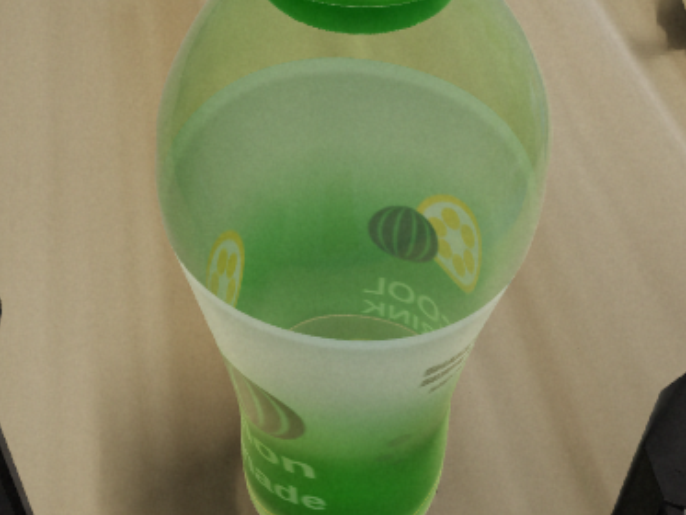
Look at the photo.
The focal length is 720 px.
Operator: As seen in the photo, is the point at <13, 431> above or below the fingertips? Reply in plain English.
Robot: The point at <13, 431> appears below the fingertips in the photo.
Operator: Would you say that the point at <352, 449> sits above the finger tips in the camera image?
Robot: No.
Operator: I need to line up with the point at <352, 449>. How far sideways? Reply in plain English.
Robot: To line the gripper up with the point at <352, 449>, it needs to move 2 millimetres to the right.
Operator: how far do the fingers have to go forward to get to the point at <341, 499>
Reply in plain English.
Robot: The point at <341, 499> lies ahead of the gripper tips, along the gripper axis, by 18 millimetres.
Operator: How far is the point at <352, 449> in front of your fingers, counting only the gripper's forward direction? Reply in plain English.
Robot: Counting only the direction the gripper points, the point at <352, 449> is ahead of the jaw tips by 7 millimetres.
